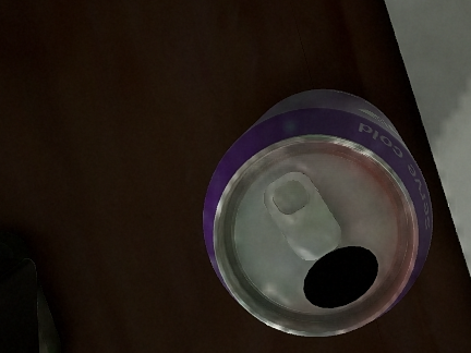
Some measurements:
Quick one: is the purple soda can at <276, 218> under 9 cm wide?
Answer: yep
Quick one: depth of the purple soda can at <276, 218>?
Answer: approximately 22.4 cm
